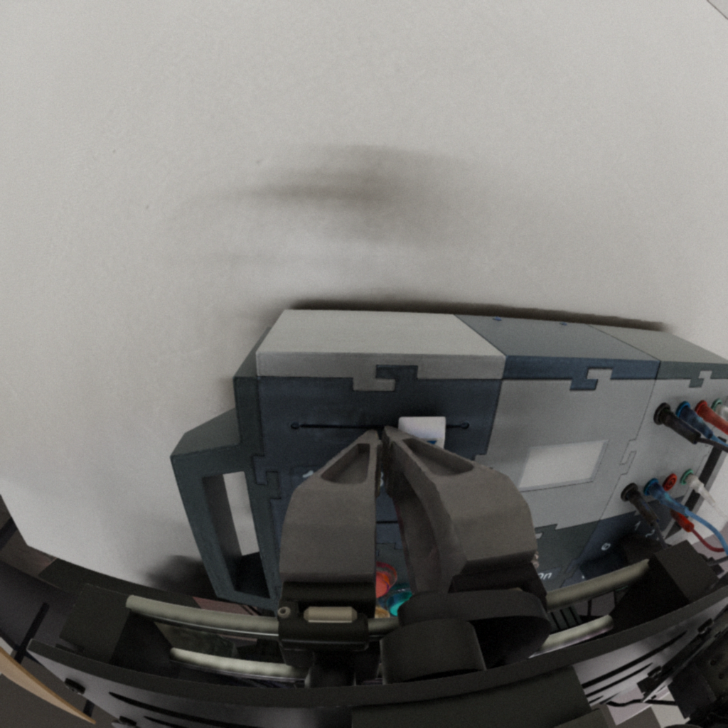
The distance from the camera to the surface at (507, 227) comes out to 8.1 inches.
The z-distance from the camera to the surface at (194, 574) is 11.8 inches.
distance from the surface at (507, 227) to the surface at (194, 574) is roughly 16.1 inches
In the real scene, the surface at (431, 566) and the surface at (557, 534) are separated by 5.4 inches, point to point.
